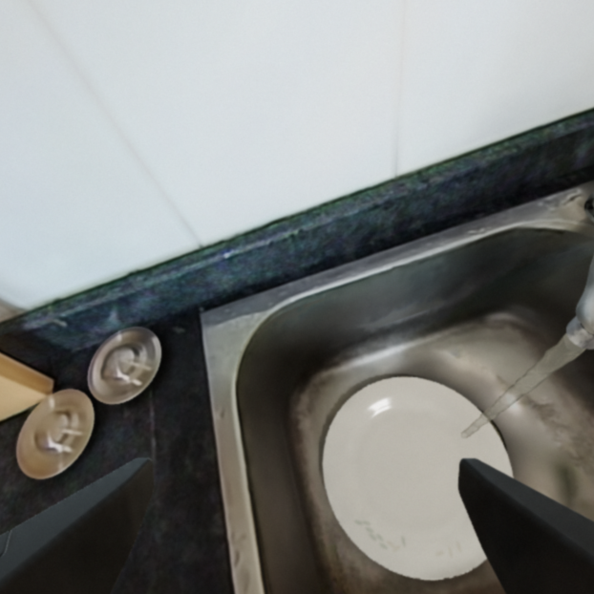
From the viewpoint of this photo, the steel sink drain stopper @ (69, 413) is 14.3 inches away.
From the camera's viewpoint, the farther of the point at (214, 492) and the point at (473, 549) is the point at (473, 549).
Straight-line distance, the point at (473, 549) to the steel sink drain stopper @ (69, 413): 16.8 inches.
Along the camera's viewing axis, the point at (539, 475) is 15.2 inches out.
